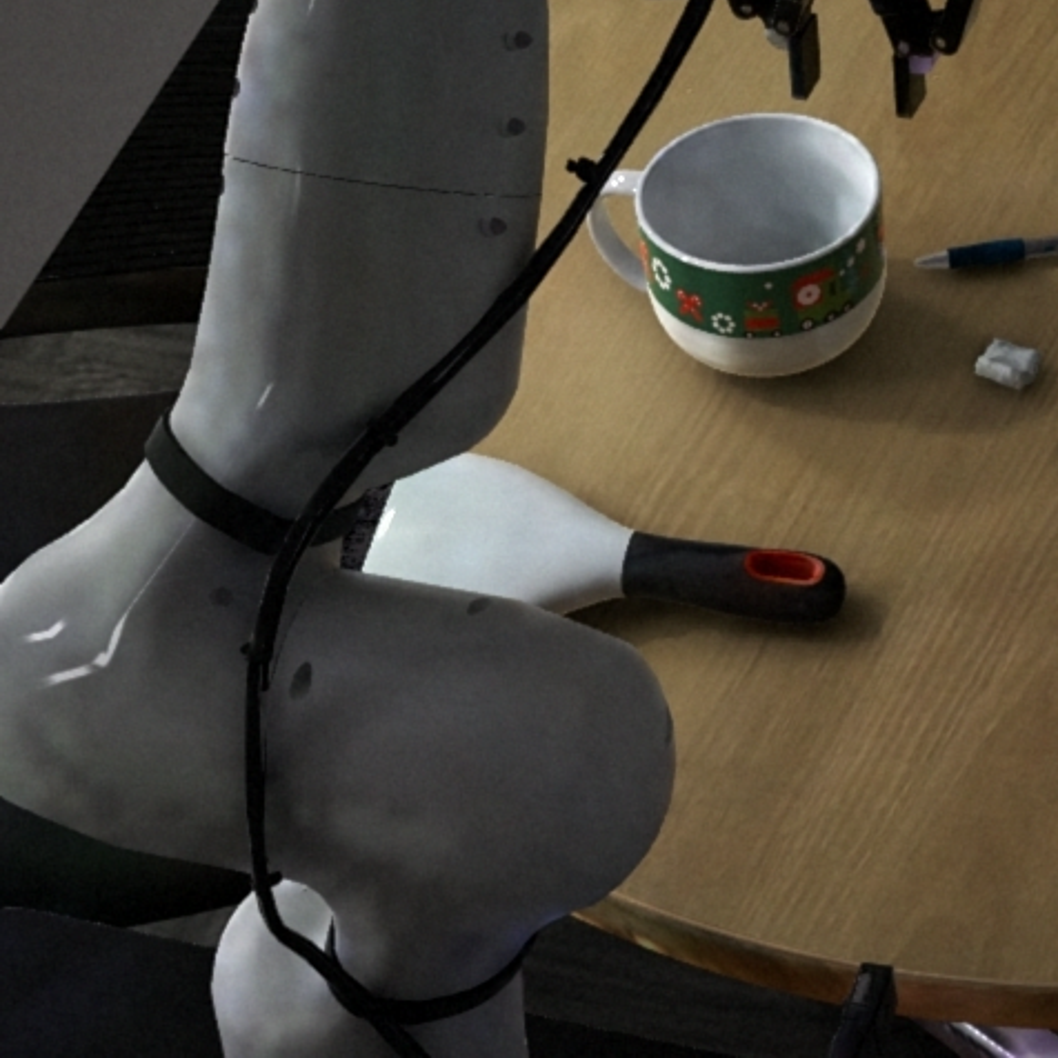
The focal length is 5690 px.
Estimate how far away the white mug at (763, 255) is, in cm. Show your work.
True size: about 13.5 cm
Edges: (696, 129), (821, 364)
Size in pixels = sqrt((821 - 696)^2 + (364 - 129)^2) = 266 px
Distance = focal length * true size / size in pixels = 5690 * 13.5 / 266 = 288.8 cm
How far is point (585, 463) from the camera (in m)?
2.750
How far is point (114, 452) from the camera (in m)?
3.196
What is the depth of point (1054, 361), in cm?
278.0
